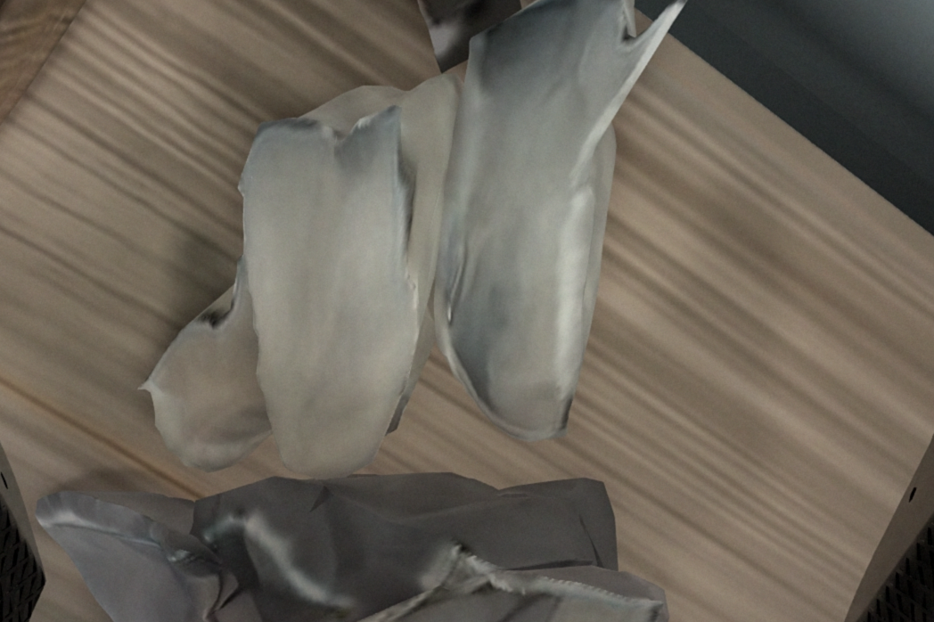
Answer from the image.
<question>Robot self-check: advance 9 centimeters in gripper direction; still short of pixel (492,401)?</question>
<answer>No.</answer>
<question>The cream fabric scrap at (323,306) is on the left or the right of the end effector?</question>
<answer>Left.</answer>
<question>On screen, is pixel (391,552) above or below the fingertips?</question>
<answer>Below.</answer>
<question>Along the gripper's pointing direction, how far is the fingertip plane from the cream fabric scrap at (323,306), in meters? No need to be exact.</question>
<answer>0.04 meters.</answer>
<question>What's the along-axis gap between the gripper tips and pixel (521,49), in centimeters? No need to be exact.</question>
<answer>8 centimeters.</answer>
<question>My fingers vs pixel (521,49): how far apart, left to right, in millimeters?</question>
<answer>13 millimeters right.</answer>
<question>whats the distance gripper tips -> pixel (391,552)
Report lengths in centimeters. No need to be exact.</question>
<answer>7 centimeters.</answer>
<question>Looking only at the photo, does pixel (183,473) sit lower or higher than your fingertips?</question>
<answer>Lower.</answer>
